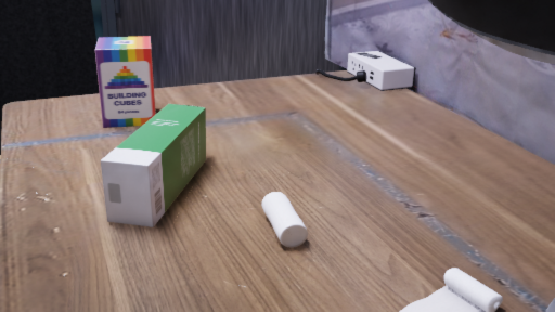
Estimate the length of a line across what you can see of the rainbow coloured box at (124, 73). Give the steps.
Physical size ≈ 14.5 cm
Edge pixels: (122, 36), (128, 126)
Size in pixels = sqrt((128 - 122)^2 + (126 - 36)^2) = 90 px
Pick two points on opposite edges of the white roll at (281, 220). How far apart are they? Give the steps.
Physical size ≈ 2.9 cm
Edge pixels: (272, 226), (295, 212)
Size in pixels = sqrt((295 - 272)^2 + (226 - 212)^2) = 27 px
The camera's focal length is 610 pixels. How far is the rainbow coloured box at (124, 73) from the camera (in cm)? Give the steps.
Depth = focal length * physical size / size in pixels = 610 * 14.5 / 90 = 98.3 cm
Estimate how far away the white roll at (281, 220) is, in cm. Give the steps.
Depth = focal length * physical size / size in pixels = 610 * 2.9 / 27 = 65.5 cm
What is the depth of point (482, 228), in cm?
69.8
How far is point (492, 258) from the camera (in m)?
0.640
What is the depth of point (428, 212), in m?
0.728
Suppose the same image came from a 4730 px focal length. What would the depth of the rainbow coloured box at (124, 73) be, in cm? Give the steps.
Depth = focal length * physical size / size in pixels = 4730 * 14.5 / 90 = 762.1 cm
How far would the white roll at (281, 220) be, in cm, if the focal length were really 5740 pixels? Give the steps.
Depth = focal length * physical size / size in pixels = 5740 * 2.9 / 27 = 616.5 cm
